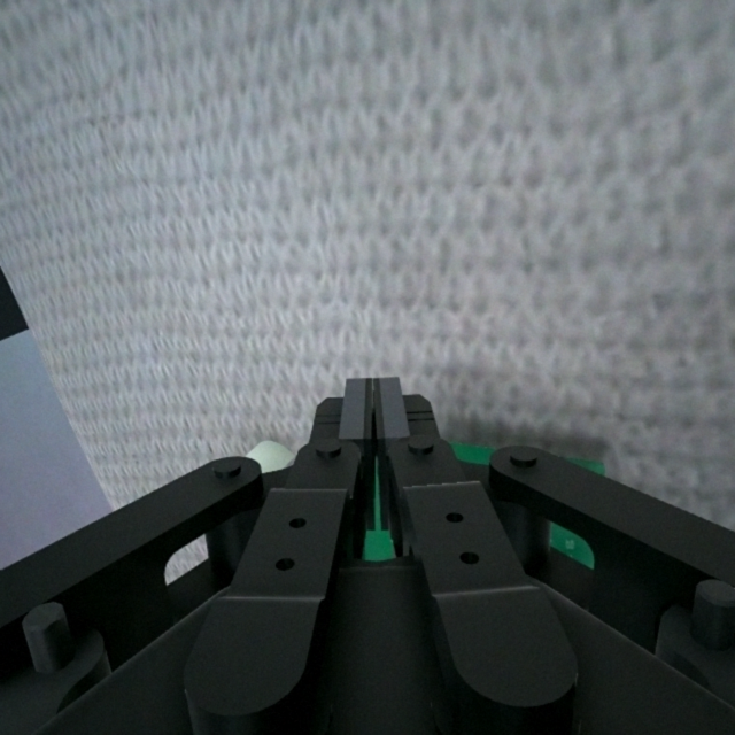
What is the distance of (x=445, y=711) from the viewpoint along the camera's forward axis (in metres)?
0.063

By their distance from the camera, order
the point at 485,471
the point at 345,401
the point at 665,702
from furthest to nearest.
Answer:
1. the point at 345,401
2. the point at 485,471
3. the point at 665,702

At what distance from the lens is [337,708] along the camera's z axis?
0.066 m

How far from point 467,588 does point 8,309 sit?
43.2cm

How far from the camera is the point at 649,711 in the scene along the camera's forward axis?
0.064 m

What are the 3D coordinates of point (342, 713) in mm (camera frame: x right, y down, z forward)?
(-3, 36, 65)

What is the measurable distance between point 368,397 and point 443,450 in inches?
1.27

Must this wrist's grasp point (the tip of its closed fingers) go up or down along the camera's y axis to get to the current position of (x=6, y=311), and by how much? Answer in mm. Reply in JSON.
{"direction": "up", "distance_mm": 52}

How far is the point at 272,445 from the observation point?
237mm

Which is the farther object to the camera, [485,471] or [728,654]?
[485,471]

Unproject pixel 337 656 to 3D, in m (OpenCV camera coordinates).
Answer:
(-0.004, 0.034, 0.072)

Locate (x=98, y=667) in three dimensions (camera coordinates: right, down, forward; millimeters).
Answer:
(-36, 40, 81)

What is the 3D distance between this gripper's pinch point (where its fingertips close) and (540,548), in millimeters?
57

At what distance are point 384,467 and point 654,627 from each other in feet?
0.182

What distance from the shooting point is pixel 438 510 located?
0.089 m

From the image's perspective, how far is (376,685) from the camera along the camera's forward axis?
0.223 feet

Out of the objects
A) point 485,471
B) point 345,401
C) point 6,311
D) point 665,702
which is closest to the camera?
point 665,702

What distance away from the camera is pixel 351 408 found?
0.138 m

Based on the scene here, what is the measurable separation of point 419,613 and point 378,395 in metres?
0.071

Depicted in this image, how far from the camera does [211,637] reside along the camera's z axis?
0.064 m

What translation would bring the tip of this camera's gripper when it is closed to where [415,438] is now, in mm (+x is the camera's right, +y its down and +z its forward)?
(7, -1, -38)

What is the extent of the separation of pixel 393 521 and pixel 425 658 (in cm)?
4.8

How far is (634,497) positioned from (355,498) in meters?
0.046

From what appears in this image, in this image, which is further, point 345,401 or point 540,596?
point 345,401

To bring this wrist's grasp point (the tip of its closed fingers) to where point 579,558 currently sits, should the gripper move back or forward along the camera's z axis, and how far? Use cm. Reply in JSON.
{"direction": "forward", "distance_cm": 3.2}

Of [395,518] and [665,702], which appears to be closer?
[665,702]

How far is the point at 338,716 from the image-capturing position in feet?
0.212
